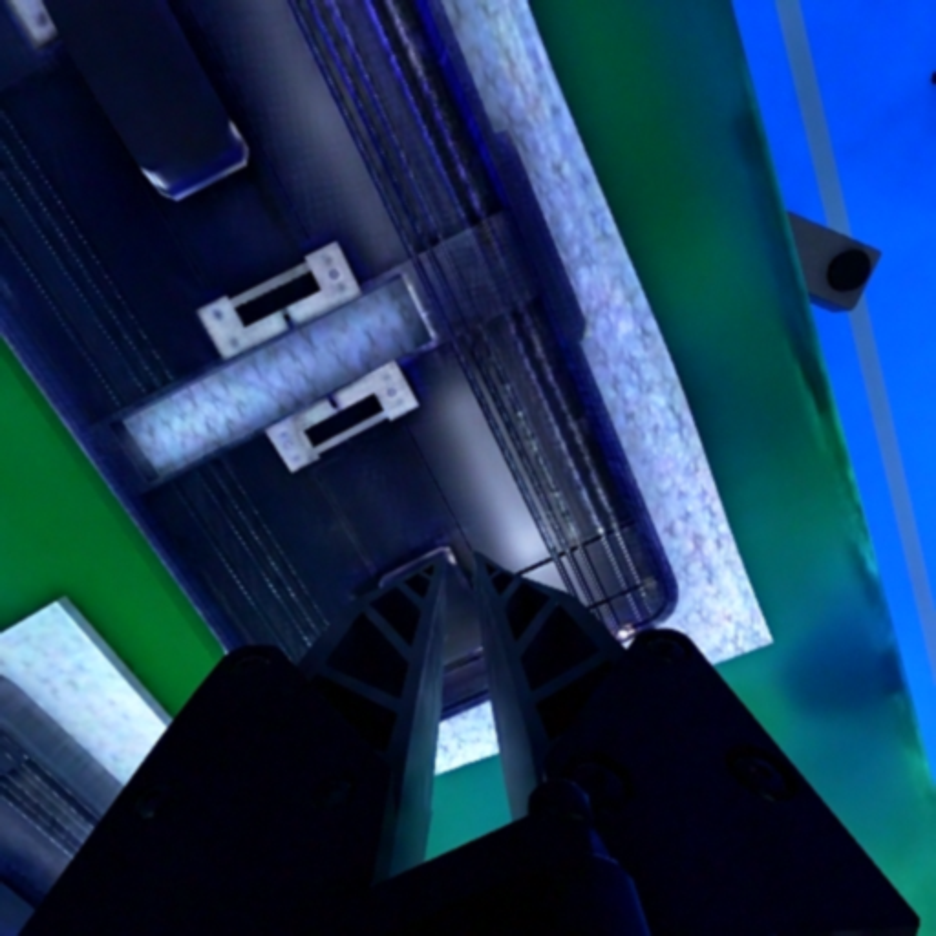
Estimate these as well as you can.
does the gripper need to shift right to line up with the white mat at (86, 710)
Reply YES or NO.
NO.
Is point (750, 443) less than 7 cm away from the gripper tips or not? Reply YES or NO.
NO.
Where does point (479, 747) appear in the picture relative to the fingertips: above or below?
Below.
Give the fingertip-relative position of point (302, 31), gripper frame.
Left: 4.3 cm / up: 14.7 cm / forward: 4.6 cm.
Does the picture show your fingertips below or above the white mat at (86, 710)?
Above.
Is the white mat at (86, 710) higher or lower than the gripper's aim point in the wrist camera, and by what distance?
Down: 8.1 cm.
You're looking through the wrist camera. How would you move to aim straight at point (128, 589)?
Left: 12.9 cm / down: 3.1 cm.
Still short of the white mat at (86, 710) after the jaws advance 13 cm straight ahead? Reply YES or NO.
NO.
